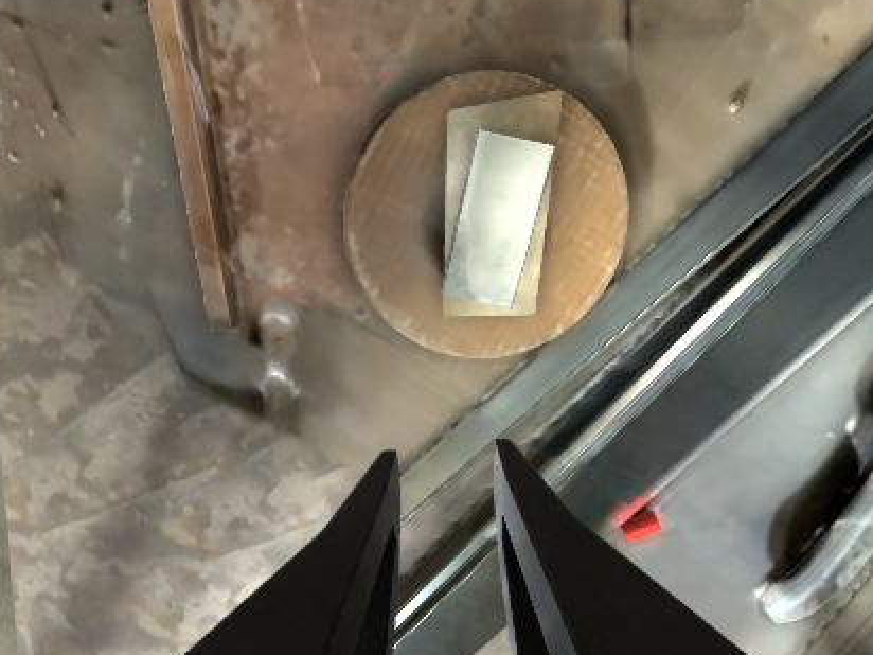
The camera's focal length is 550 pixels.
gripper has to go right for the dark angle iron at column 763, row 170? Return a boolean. True
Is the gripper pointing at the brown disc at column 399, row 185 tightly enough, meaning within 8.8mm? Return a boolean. False
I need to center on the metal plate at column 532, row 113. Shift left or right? right
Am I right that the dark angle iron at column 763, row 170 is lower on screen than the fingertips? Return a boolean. False
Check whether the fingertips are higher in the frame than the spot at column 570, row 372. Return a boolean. False
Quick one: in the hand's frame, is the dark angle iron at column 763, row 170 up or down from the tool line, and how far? 15mm up
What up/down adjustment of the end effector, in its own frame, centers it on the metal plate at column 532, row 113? 41mm up
